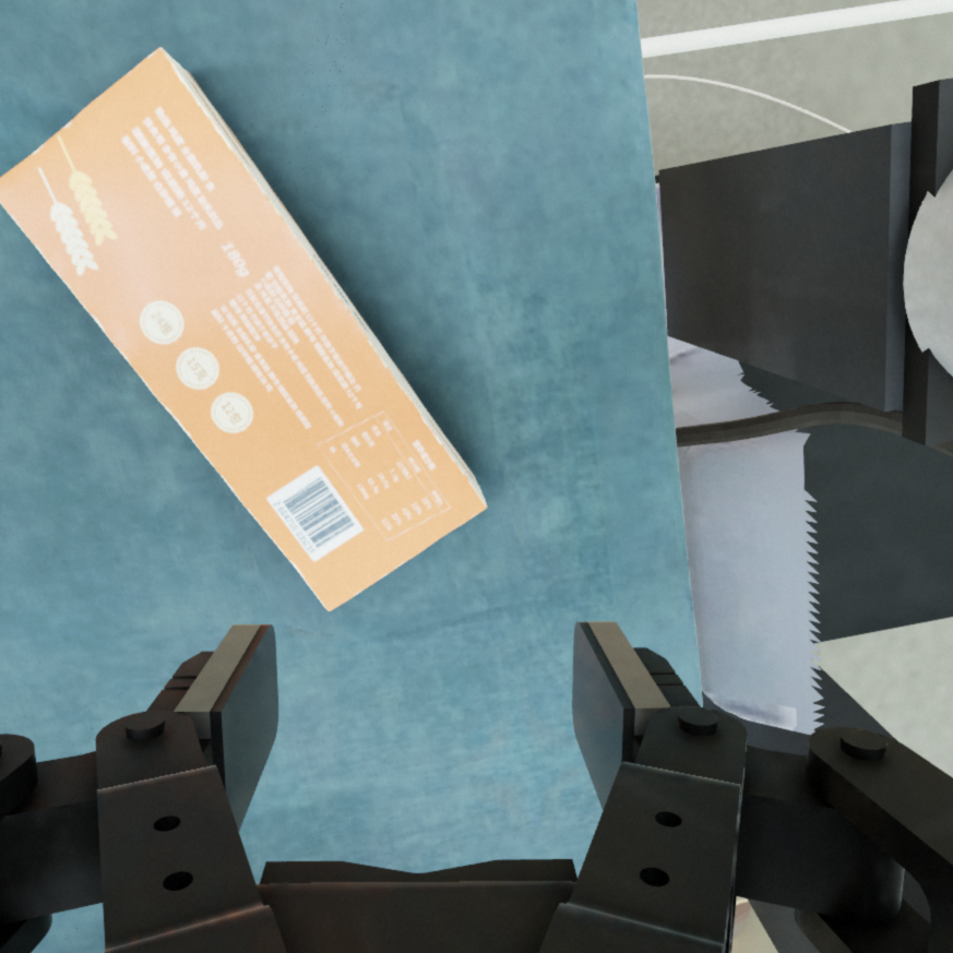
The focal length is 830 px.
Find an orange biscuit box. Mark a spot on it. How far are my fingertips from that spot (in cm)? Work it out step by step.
Where the fingertips would meet: at (424, 680), depth ~ 15.0 cm
Orange biscuit box: at (173, 272), depth ~ 33.5 cm
Forward = object depth - fingertip depth = 33.5 - 15.0 = 18.5 cm
Right of the fingertips ~ -10.2 cm
Down from the fingertips ~ -11.8 cm
Distance = sqrt(forward**2 + right**2 + down**2) = sqrt(18.5**2 + (-10.2)**2 + (-11.8)**2) = 24.2 cm
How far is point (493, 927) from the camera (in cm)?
7.4
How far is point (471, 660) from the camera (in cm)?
45.4
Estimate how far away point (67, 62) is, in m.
0.357
